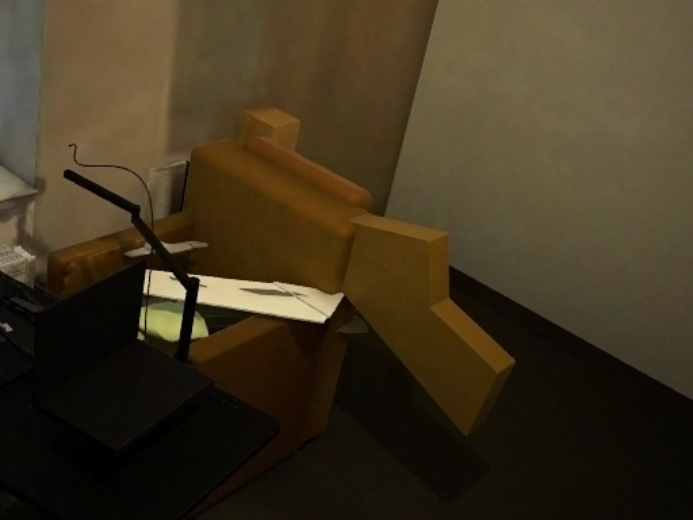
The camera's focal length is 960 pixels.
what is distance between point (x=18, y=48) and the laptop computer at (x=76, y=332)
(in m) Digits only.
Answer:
1.27
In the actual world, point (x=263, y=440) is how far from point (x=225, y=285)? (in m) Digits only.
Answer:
0.79
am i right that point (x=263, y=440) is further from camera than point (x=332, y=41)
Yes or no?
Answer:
No
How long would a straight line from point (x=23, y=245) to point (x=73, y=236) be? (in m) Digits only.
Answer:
0.20
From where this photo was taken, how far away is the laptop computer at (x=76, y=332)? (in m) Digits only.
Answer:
2.19
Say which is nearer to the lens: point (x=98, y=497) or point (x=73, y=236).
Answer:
point (x=98, y=497)
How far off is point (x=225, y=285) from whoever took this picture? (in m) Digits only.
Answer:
3.04
